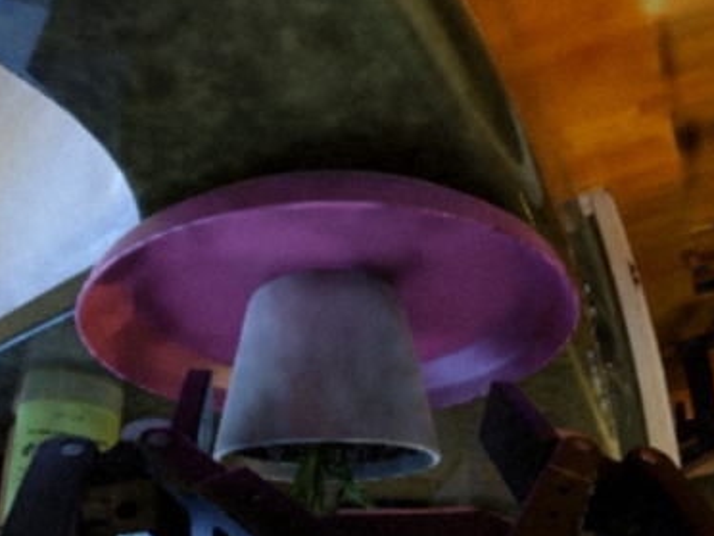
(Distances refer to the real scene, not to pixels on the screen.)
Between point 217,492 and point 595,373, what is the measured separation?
0.988 feet

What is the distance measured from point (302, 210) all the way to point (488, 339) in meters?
0.121

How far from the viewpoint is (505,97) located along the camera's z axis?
0.142 metres

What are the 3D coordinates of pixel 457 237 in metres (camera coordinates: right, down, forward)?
(0.033, -0.010, 0.175)

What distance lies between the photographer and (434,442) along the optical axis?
0.168 m

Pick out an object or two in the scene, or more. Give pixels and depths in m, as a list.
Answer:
- small potted plant (302, 329): 0.170 m

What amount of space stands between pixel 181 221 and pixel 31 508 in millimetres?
75

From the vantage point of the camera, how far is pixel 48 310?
22.4 centimetres

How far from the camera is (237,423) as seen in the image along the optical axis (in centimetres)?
16.0

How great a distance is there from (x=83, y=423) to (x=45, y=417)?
2.1 centimetres

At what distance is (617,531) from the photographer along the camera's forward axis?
0.392 feet

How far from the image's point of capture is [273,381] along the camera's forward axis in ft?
0.529

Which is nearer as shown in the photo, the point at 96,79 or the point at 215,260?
the point at 96,79

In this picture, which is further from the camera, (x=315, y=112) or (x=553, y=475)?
(x=315, y=112)

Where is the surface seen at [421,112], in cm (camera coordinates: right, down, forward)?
(1.7, -3.8, 13.2)

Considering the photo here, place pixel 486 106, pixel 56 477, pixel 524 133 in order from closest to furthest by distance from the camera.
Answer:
pixel 56 477
pixel 486 106
pixel 524 133

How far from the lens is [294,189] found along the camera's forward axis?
0.126 meters

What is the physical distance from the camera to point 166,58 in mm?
111
